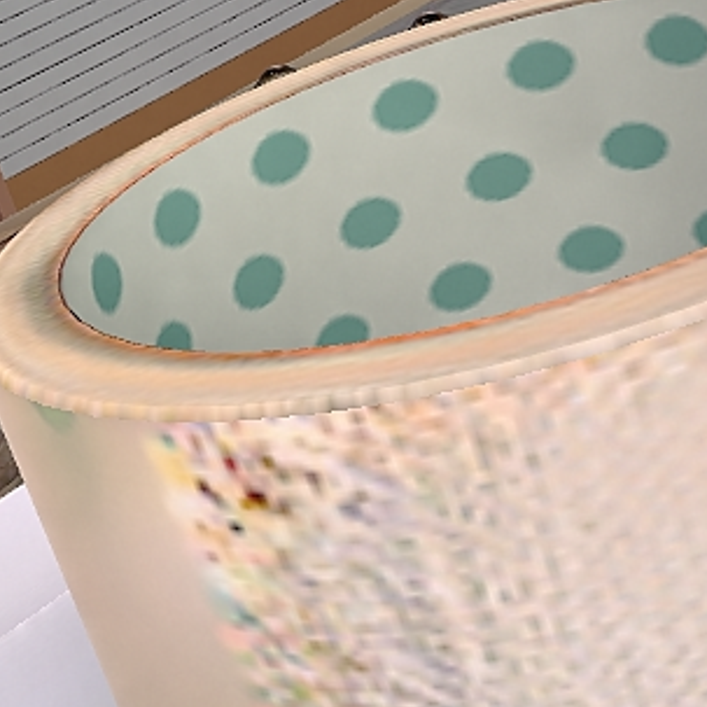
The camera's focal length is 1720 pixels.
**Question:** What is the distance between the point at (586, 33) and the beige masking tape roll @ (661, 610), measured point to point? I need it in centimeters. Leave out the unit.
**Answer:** 8.4

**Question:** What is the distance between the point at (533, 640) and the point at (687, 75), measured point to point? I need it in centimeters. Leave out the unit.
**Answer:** 8.3

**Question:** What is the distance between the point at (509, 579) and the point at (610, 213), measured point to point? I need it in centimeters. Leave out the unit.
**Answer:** 8.5

